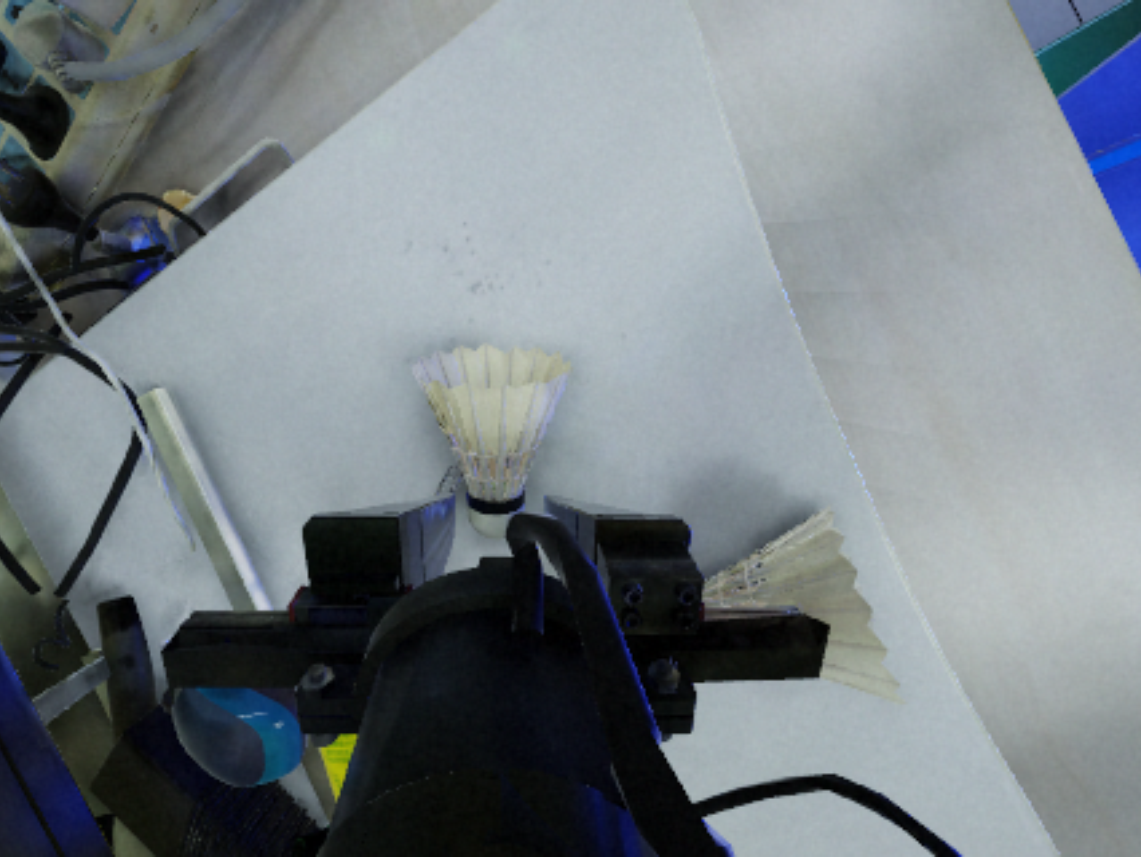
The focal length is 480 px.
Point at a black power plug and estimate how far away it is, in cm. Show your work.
Location: (41, 194)
Edge pixels: (4, 216), (52, 179)
Size in pixels = √((52 − 4)² + (216 − 179)²) = 61 px
Real size ≈ 3.3 cm
Distance = focal length × real size ÷ size in pixels = 480 × 3.3 ÷ 61 = 26.0 cm
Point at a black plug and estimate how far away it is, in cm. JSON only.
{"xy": [30, 113], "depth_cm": 27.6}
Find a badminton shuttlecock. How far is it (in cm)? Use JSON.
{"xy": [472, 397], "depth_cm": 16.7}
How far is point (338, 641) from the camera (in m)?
0.13
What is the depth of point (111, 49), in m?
0.27
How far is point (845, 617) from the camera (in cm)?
15.3
